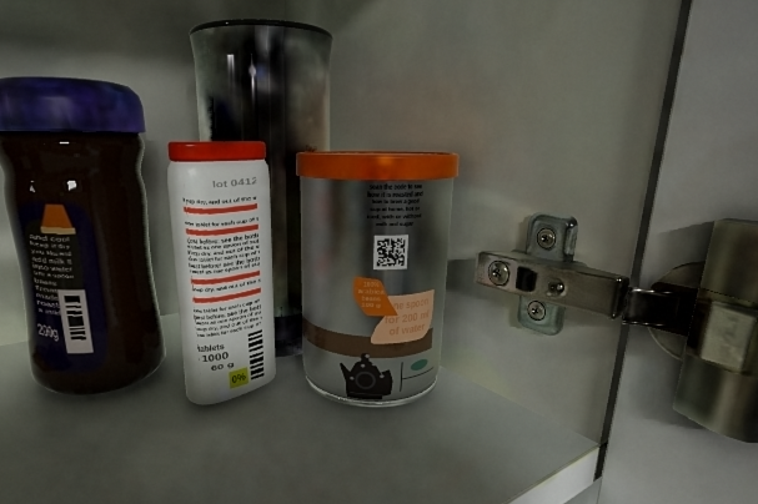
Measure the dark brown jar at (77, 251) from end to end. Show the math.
Actual span ≈ 12.2 cm
Endpoints: (65, 131), (93, 394)
Span in pixels = √((93 − 65)² + (394 − 131)²) = 264 px
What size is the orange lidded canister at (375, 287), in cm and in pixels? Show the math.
Actual span ≈ 10.4 cm
Endpoints: (374, 406), (376, 181)
Span in pixels = √((376 − 374)² + (406 − 181)²) = 225 px
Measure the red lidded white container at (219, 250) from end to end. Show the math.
Actual span ≈ 11.9 cm
Endpoints: (216, 141), (228, 400)
Span in pixels = √((228 − 216)² + (400 − 141)²) = 259 px
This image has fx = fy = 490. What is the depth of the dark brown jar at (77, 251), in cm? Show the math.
Depth = focal length × actual span ÷ span in pixels = 490 × 12.2 ÷ 264 = 22.6 cm
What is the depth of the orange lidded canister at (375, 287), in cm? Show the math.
Depth = focal length × actual span ÷ span in pixels = 490 × 10.4 ÷ 225 = 22.6 cm
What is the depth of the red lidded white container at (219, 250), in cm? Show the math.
Depth = focal length × actual span ÷ span in pixels = 490 × 11.9 ÷ 259 = 22.5 cm
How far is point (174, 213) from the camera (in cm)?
21.0
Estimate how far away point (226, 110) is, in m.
0.247
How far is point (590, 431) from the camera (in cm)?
20.9
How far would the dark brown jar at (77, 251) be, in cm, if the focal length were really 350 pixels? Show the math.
Depth = focal length × actual span ÷ span in pixels = 350 × 12.2 ÷ 264 = 16.2 cm
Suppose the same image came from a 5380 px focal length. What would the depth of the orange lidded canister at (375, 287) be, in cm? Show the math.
Depth = focal length × actual span ÷ span in pixels = 5380 × 10.4 ÷ 225 = 248.7 cm
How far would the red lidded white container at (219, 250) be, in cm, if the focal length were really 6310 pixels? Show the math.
Depth = focal length × actual span ÷ span in pixels = 6310 × 11.9 ÷ 259 = 289.9 cm
